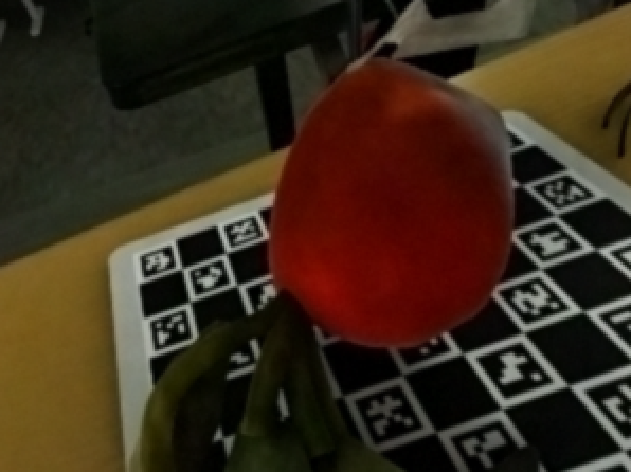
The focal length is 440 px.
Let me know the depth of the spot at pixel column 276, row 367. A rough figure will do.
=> 10 cm
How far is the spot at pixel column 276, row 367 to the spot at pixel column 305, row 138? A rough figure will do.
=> 6 cm
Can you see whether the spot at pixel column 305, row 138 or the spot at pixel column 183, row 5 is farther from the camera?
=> the spot at pixel column 183, row 5
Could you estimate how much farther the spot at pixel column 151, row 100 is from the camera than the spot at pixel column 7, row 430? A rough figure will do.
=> 18 cm
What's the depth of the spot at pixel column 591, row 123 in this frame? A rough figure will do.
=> 23 cm
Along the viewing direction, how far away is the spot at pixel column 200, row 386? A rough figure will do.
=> 10 cm
